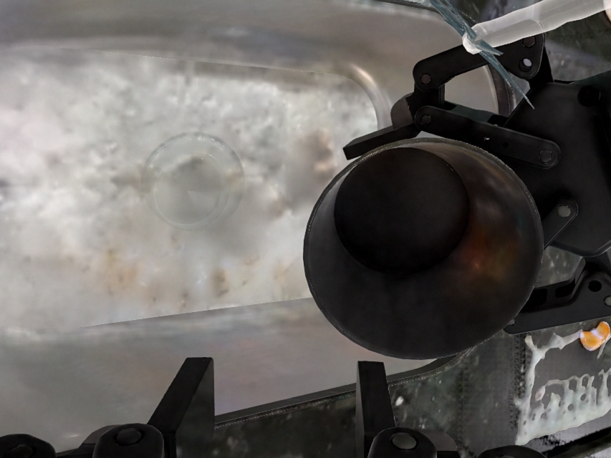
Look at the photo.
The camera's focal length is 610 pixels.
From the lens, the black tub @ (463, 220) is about 0.322 m away.
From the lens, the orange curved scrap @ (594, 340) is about 0.602 m away.
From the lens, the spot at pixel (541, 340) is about 0.572 m away.
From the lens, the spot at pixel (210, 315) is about 0.570 m away.
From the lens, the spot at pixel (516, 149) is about 0.266 m away.
